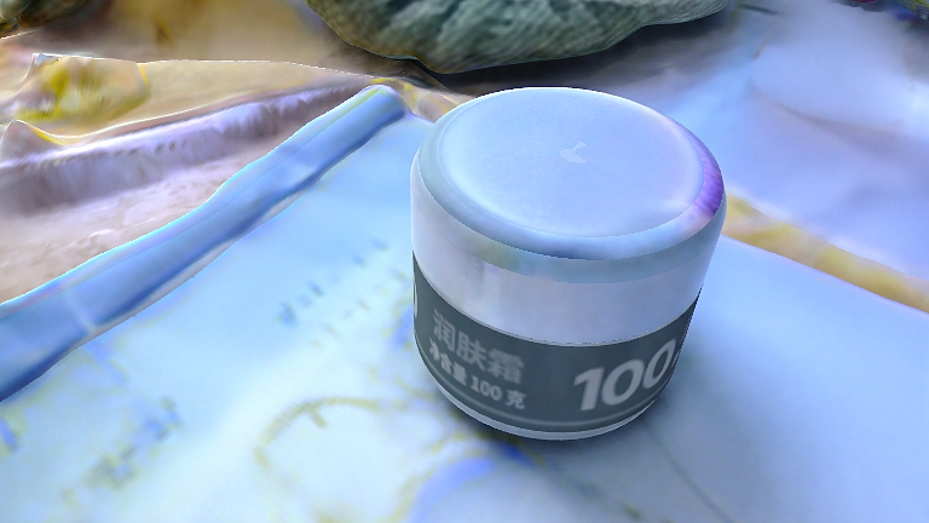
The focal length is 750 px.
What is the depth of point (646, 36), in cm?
33.8
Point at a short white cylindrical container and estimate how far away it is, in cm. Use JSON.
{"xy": [453, 355], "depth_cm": 15.5}
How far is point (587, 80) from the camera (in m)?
0.305
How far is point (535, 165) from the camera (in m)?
0.144
